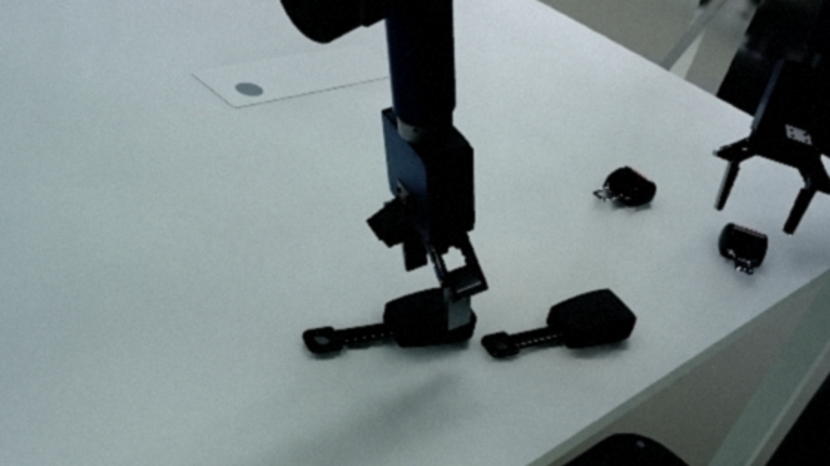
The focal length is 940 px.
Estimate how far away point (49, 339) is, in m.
0.757
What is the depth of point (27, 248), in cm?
83.9
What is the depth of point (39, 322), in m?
0.769
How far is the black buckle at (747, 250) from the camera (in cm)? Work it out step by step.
True size: about 5.5 cm
Endpoints: (717, 241), (764, 256)
Size in pixels = sqrt((764 - 717)^2 + (256 - 241)^2) = 49 px
Depth = focal length * true size / size in pixels = 940 * 5.5 / 49 = 105.5 cm
